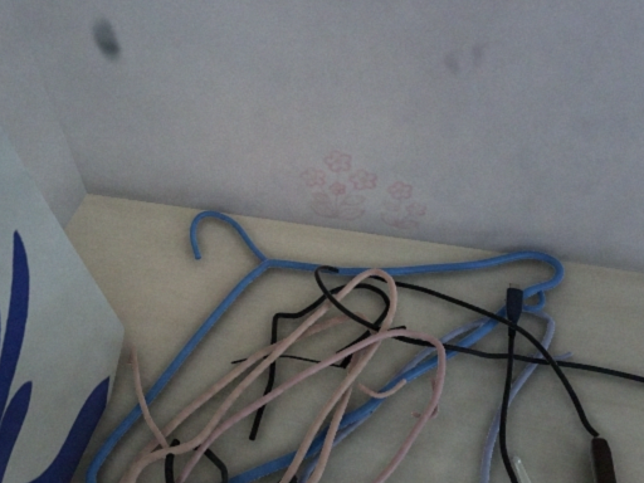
How far is the thin pink tube seen at (268,360) from me, looking through this camera? Use inches. Tell me briefly. I'd say 14.6 in.
Depth reading at point (62,68)? Use inches. Tell me briefly. Close to 15.8 in.
Tell me by how much the blue hanger seen at (194,342) is farther from the camera than point (20,258). Use inches. Tell me briefly. It's 6.2 in farther away.
What's nearer the camera in this picture, point (243,155) or point (438,27)? Tell me briefly. Point (438,27) is closest.
Work out how far point (244,447) is from the camera's viewpoint. Use inches. Tell me briefly. Roughly 14.3 in.
Please tell me the depth of point (313,464) as seen from the camera. Use inches. Tell me briefly. Depth: 13.8 in.
Point (337,180) is how far from the camera? Use inches. Tell me briefly. It's about 17.9 in away.
